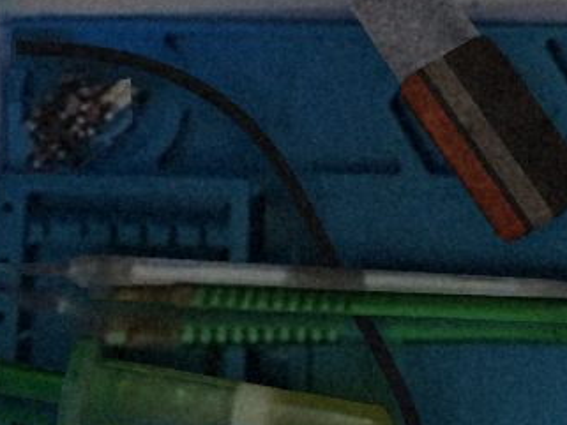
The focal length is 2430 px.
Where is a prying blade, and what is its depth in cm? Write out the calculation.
Position in the image: (521, 180)
Edges: (409, 109), (499, 47)
Span in pixels = √((499 − 409)² + (109 − 47)²) = 109 px
Real span ≈ 3.0 cm
Distance from the camera = focal length × real span / span in pixels = 2430 × 3.0 / 109 = 66.9 cm
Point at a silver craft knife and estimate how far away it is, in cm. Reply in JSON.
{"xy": [138, 268], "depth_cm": 64.5}
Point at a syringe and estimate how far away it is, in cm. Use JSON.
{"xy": [188, 406], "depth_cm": 62.9}
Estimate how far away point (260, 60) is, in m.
0.676
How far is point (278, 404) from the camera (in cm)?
62.6
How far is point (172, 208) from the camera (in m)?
0.665
